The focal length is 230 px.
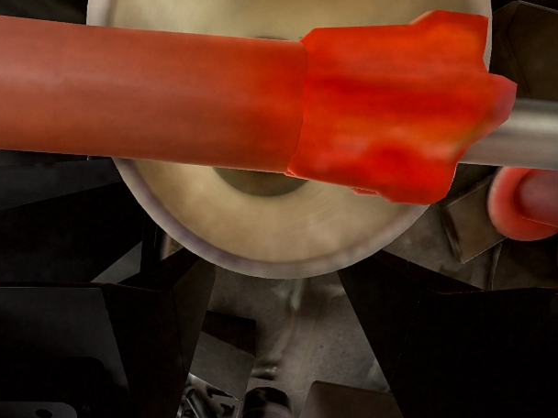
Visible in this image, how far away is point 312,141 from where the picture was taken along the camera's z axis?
0.03 metres

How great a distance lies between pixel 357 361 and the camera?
0.565 feet

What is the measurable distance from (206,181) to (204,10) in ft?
0.17

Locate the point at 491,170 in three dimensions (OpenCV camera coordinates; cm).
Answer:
(11.5, -2.1, 14.6)

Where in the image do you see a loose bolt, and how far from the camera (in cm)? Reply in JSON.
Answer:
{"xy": [192, 395], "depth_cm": 15.8}

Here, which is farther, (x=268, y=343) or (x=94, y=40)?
(x=268, y=343)

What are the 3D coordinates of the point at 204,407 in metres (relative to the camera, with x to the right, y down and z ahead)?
(-0.057, 0.147, 0.163)

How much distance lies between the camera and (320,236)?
6.6 centimetres

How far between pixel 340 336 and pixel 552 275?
0.14 meters

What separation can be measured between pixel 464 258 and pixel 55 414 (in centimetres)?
18.6

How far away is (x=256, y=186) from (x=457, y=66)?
0.09 m

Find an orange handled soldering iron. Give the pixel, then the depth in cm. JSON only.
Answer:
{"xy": [427, 123], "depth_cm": 3.0}

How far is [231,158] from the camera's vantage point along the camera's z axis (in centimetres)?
3.3

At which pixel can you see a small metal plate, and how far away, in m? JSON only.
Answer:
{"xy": [476, 231], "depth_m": 0.148}

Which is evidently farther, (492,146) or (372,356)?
(372,356)

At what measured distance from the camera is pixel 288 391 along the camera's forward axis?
0.17 m

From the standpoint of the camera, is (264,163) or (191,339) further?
(191,339)

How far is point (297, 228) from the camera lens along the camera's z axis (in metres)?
0.07

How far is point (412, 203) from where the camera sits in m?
0.04

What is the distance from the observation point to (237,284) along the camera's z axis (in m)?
0.15
